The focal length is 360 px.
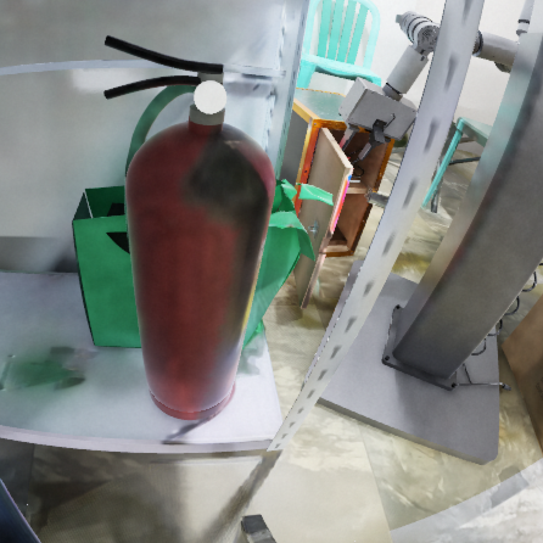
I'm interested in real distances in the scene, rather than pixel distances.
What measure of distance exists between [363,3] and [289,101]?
147.3cm

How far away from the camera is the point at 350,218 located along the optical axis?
105.8cm

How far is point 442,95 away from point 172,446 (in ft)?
1.954

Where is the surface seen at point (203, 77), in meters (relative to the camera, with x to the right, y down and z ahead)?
(-0.056, -0.168, 0.273)

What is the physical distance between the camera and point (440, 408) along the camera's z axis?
0.691 metres

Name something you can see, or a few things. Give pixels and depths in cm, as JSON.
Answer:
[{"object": "green plastic chair", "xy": [306, 65], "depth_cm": 143.0}, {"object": "red fire extinguisher", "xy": [217, 203], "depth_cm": 29.6}]

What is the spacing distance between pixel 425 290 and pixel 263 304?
0.355 m

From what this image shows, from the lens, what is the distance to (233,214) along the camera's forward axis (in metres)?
0.307

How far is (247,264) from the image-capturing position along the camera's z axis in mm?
368

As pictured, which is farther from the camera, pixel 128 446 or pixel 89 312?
pixel 89 312

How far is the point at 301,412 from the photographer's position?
493mm

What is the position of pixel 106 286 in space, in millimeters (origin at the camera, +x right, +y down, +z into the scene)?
(-264, 28, 532)

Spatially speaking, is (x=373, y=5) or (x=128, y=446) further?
(x=373, y=5)

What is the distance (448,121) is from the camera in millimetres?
221

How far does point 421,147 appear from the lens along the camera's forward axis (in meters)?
0.233

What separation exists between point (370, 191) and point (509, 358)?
627 mm

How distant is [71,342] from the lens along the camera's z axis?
2.041 feet

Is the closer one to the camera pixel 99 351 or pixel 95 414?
pixel 95 414
